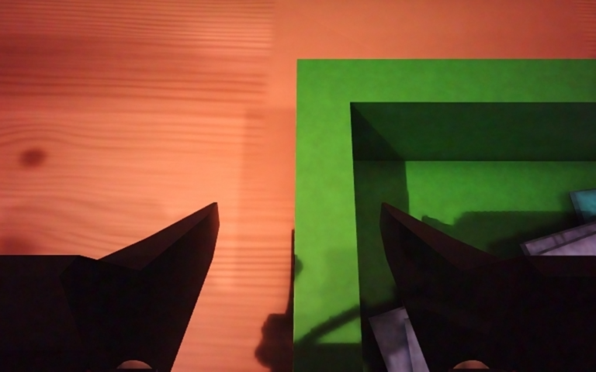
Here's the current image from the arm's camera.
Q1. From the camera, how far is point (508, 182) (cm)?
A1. about 20 cm

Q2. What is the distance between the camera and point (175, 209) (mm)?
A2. about 197 mm

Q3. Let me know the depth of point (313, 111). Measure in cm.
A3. about 15 cm

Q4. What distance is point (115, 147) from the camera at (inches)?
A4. about 8 in

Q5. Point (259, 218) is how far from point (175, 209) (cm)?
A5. about 5 cm

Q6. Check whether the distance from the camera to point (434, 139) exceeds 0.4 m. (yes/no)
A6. no

